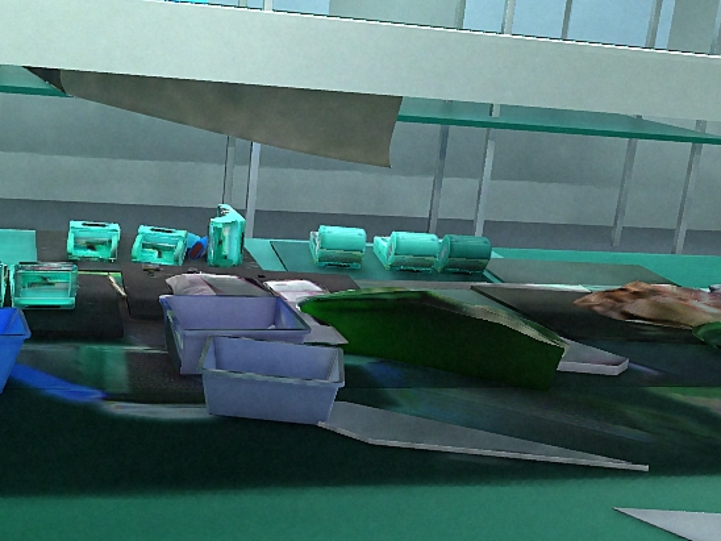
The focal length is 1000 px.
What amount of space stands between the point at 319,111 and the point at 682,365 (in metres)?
0.59

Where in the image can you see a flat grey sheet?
[421,437]

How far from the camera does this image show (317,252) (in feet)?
5.45

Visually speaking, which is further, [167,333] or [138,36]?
[167,333]

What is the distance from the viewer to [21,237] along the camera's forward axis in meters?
1.66

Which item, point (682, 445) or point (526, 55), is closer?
point (526, 55)

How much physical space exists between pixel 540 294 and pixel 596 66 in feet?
2.87

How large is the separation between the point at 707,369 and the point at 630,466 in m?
0.40

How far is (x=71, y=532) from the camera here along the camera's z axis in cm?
76.4

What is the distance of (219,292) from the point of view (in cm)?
126.5

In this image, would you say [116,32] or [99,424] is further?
[99,424]

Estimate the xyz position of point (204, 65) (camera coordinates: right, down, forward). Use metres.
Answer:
(-0.107, -0.141, 0.682)

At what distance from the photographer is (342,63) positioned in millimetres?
712

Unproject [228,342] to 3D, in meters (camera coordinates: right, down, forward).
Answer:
(-0.145, 0.080, 1.094)

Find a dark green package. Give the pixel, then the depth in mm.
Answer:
(492, 353), 1202 mm

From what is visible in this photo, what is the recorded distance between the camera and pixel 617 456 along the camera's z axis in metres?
1.04

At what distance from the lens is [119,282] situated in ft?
4.71

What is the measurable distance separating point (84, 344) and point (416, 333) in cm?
39.8

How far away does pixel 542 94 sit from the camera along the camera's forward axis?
0.77m
